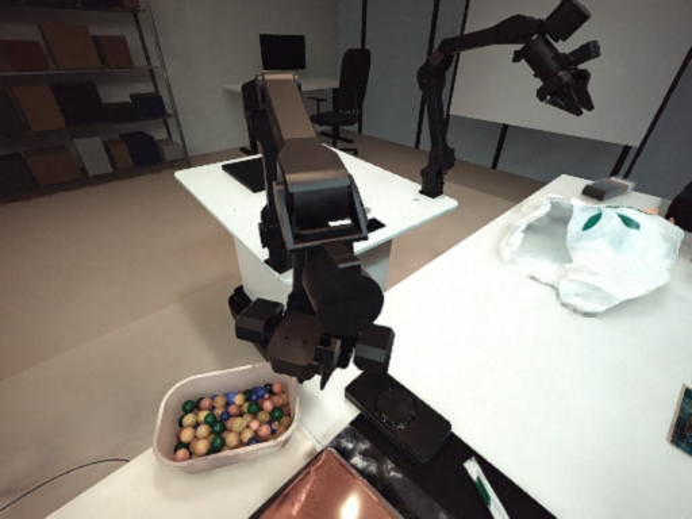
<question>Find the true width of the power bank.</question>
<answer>~71 mm</answer>
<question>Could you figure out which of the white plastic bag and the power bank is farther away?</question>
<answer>the white plastic bag</answer>
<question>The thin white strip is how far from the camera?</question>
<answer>~388 mm</answer>
